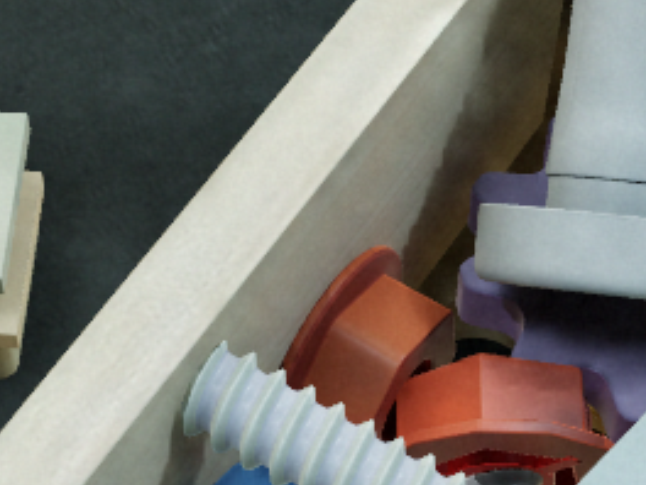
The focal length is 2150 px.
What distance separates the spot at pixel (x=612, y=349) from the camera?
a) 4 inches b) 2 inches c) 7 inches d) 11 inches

d

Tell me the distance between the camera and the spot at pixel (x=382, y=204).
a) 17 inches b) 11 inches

b

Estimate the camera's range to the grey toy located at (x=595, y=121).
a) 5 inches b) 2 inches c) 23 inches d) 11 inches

d

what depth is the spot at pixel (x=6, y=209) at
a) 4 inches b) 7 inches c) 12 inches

c

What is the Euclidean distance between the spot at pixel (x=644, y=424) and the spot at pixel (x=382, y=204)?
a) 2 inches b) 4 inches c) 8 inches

a

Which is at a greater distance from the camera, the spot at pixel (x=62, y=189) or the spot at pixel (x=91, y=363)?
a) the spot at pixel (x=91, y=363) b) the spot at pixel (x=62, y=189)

b

